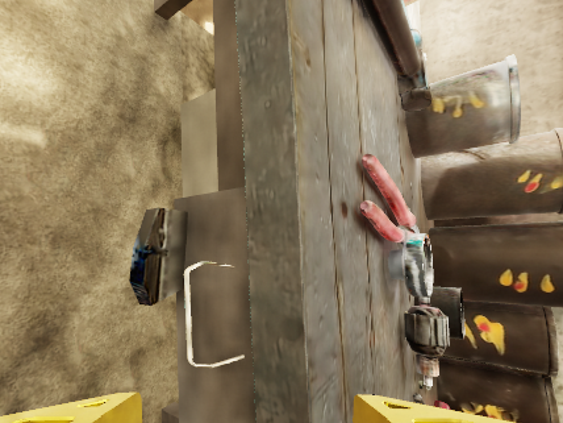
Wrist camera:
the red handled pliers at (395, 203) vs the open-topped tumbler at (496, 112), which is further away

The open-topped tumbler

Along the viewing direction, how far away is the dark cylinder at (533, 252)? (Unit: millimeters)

Around 422 millimeters

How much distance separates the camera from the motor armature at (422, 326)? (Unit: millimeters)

Around 295 millimeters

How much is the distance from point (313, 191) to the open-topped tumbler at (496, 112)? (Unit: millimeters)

Around 321 millimeters

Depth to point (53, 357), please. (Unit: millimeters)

Around 634 millimeters

